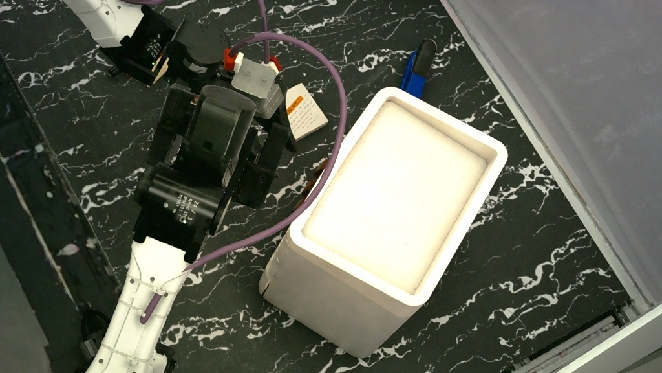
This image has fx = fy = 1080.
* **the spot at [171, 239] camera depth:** 3.4 feet
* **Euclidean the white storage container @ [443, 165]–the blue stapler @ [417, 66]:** 1.0 feet
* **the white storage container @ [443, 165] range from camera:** 4.8 feet
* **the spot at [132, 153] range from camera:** 5.3 feet
